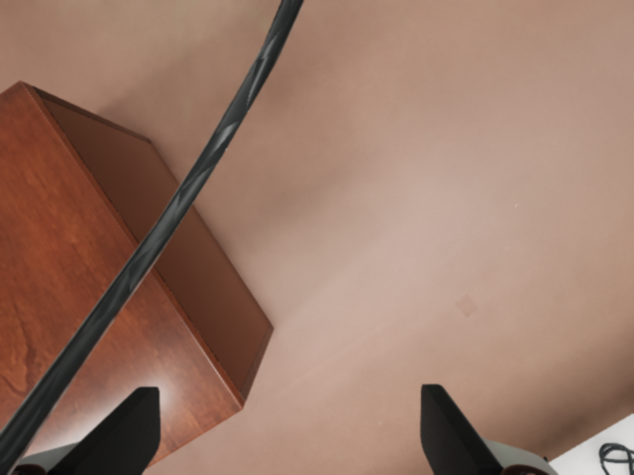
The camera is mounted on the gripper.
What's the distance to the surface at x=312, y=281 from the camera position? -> Roughly 19.6 in
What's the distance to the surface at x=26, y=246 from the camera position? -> Roughly 11.1 in
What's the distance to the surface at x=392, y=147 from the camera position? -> Roughly 19.0 in
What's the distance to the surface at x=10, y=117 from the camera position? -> Roughly 10.8 in
